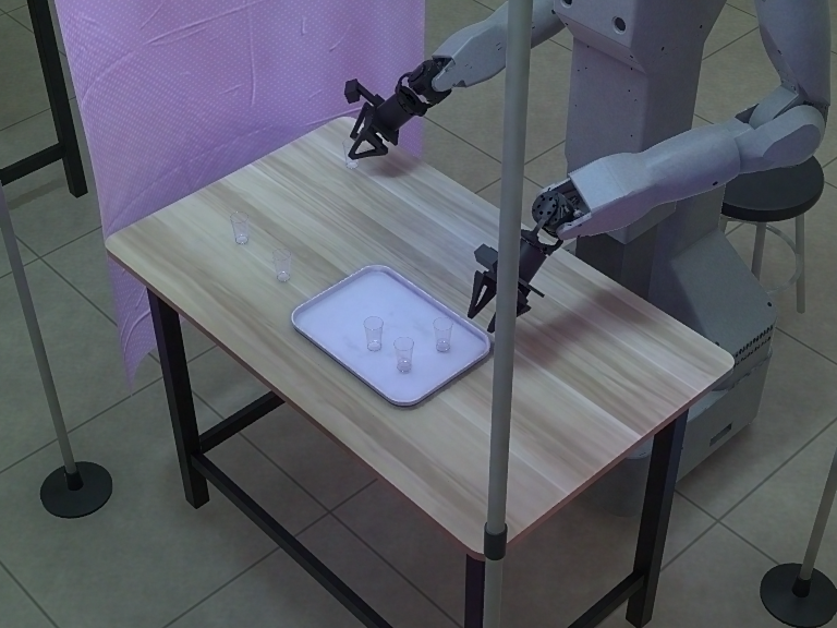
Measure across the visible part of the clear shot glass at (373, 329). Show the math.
True size ≈ 5.9 cm
Edge pixels: (373, 316), (373, 350)
Size in the image = 350 - 316 = 34 px
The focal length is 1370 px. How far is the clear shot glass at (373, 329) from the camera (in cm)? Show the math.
Distance from the camera = focal length * true size / size in the image = 1370 * 5.9 / 34 = 237.7 cm
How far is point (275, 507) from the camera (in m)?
3.03
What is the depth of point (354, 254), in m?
2.52
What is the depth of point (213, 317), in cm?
239.5
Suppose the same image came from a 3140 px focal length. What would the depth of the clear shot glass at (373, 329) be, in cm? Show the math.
Distance from the camera = focal length * true size / size in the image = 3140 * 5.9 / 34 = 544.9 cm
